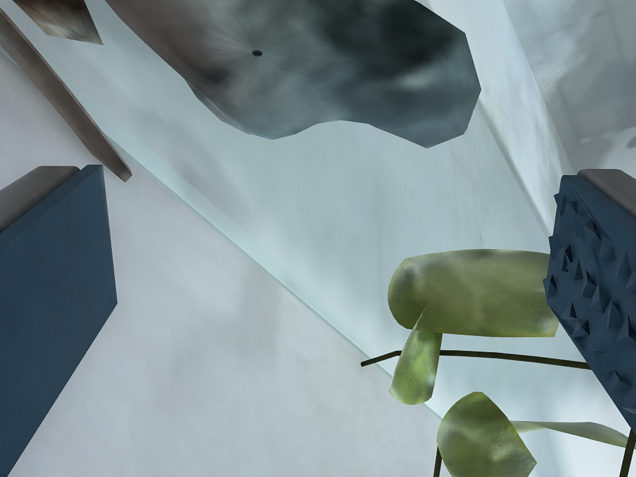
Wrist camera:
**Estimate the distance from the camera to point [27, 380]. Measure in centimeters. Format: JSON**
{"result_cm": 6.9}

**Give me the range from the camera to the small plant near [418, 297]. Measure in centimeters. Format: JSON**
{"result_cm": 19.8}

**How far apart, point to point, are the thin brown plant fragment near [46, 76] and point [23, 415] (centimeters)? Format: JSON**
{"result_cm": 8.4}

**Quick one: depth of point [23, 415] (centimeters)? Format: JSON**
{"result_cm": 6.8}

**Length of the straight line joining the small plant near [418, 297] and point [464, 476] (centimeters)? Format: JSON**
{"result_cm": 6.2}

